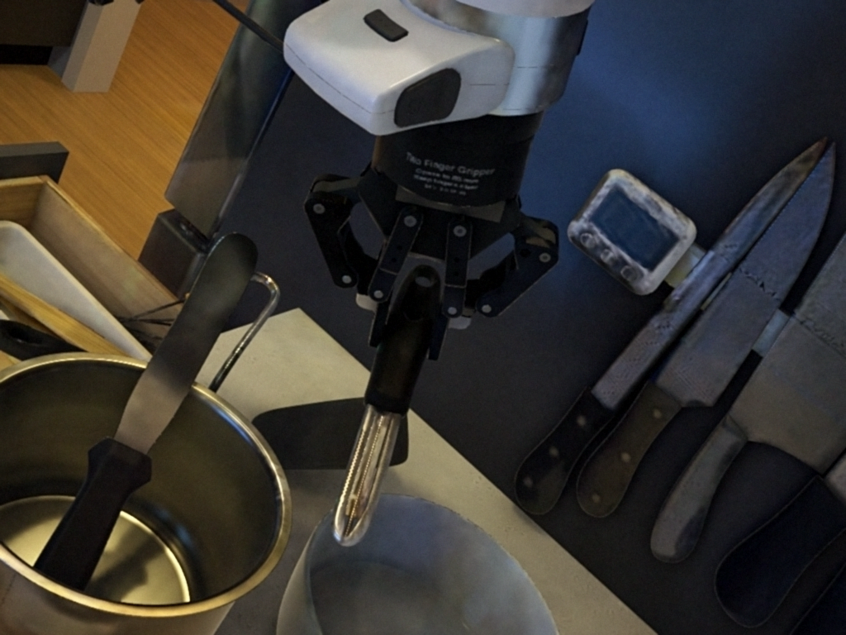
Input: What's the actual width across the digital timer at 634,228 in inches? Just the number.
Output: 3.1
